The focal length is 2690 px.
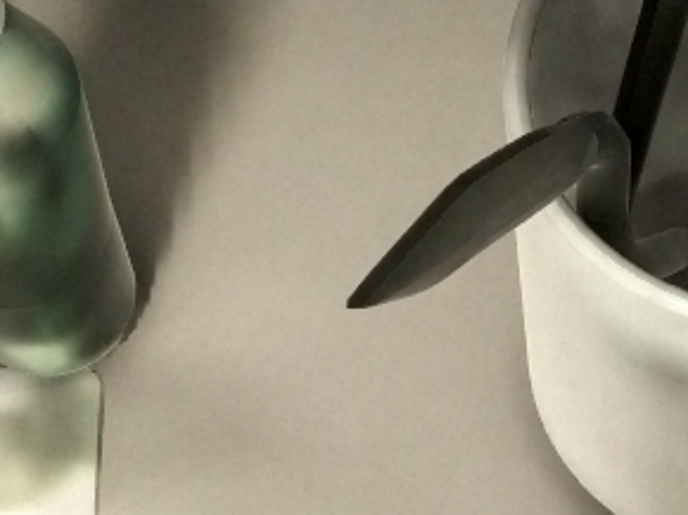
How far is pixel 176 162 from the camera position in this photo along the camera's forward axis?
80.3 centimetres

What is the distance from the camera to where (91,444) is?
2.516 ft

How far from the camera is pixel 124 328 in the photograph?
2.534ft

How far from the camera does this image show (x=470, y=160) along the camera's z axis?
0.796 m

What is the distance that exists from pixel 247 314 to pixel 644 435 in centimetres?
16.0

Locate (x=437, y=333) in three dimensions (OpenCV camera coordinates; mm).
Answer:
(27, 22, 775)

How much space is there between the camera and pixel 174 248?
0.792 metres

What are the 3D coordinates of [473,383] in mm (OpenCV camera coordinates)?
(37, 36, 768)

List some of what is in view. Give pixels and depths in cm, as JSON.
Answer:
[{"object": "black spatula", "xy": [546, 162], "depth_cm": 50.8}, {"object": "green bottle", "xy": [27, 276], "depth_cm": 71.1}]

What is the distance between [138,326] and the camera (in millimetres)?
784

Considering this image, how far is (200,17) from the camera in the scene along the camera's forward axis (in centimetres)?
82.2

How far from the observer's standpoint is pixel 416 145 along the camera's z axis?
0.799 metres

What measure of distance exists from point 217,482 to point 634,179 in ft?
0.517

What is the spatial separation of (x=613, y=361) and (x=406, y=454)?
0.145 metres
